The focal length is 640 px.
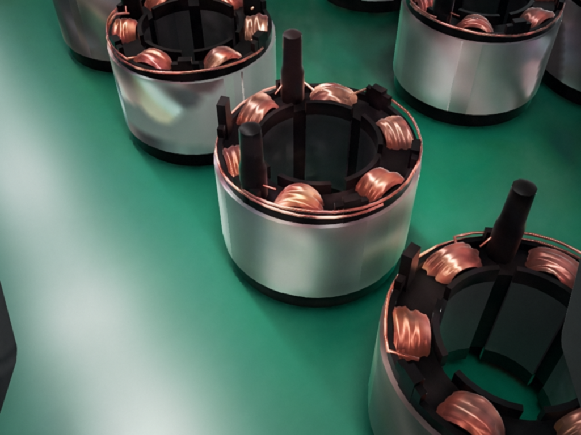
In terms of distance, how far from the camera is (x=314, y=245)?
140 mm

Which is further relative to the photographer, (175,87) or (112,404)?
(175,87)

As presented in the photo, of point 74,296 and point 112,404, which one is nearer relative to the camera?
point 112,404

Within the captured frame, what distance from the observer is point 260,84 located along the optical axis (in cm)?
18.4

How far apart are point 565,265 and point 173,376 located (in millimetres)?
88

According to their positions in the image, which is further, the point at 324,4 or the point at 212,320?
the point at 324,4

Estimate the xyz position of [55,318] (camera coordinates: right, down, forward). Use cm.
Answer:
(-5.8, 2.5, 15.8)

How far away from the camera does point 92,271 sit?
16.8cm

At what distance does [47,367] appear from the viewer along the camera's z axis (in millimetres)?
149

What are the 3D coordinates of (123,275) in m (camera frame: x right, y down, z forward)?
(-0.044, 0.015, 0.167)

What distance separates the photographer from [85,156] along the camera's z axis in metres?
0.199

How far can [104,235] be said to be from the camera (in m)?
0.177

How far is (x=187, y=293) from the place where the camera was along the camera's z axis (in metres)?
0.163

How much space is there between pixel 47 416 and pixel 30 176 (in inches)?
3.18

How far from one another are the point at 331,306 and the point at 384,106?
5.2 centimetres

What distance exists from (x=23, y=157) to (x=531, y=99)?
0.551 feet

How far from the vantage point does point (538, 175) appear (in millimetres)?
192
